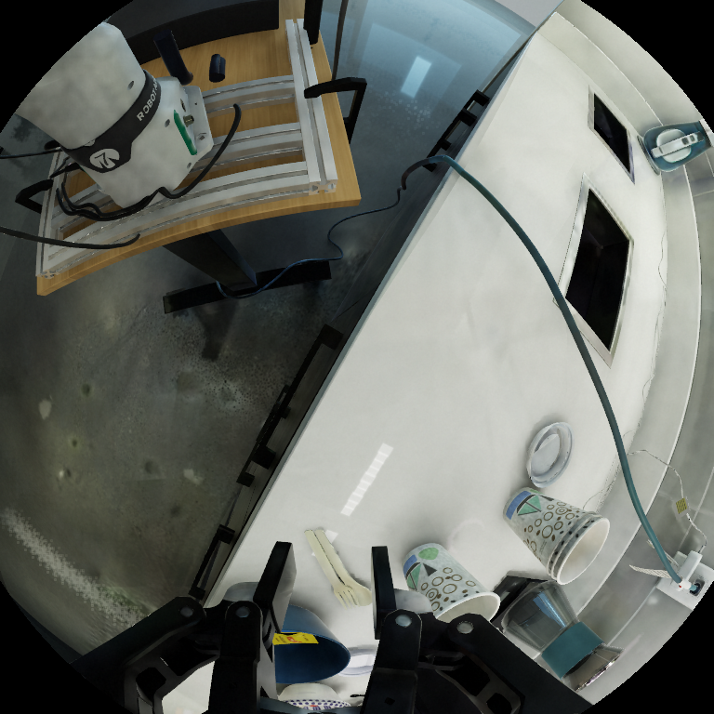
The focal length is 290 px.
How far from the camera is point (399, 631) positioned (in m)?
0.06

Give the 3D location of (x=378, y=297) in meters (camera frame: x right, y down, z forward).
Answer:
(0.021, -0.058, 0.277)

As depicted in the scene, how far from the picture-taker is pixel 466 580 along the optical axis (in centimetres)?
21.9

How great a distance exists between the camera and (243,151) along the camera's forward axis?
0.998 ft

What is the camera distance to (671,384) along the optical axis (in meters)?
0.33

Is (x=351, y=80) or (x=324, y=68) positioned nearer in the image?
(x=351, y=80)

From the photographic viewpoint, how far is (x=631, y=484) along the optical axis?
18.0 centimetres

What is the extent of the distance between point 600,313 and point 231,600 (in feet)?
1.98

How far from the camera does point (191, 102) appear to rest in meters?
0.25

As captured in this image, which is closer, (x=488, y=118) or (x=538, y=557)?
(x=538, y=557)

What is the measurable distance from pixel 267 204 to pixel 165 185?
145 mm

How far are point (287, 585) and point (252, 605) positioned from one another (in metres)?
0.03

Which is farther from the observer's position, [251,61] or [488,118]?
[251,61]

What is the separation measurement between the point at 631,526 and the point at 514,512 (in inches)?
12.33

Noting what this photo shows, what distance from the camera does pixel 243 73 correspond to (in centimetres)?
31.6

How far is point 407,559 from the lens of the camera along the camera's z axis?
0.950 ft

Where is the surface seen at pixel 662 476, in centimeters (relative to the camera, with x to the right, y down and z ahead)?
(55.2, 21.6, 28.0)
